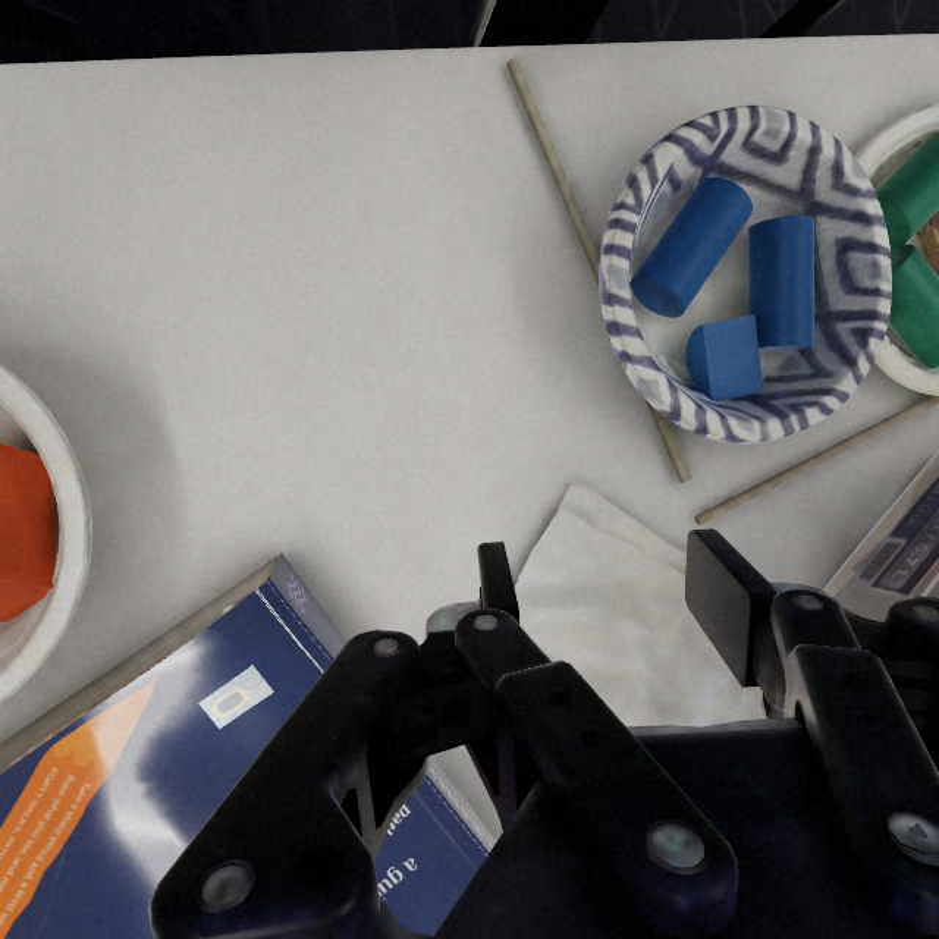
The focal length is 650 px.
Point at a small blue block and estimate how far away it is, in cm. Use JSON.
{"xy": [738, 370], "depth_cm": 31.5}
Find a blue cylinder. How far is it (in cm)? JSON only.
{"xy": [712, 222], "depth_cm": 29.5}
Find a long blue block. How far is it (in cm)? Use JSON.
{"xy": [775, 251], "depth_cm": 30.7}
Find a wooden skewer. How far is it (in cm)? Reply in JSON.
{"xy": [546, 150], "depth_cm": 30.5}
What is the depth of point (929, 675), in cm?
11.2
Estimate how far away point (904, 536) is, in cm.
33.2
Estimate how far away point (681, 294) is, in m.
0.294
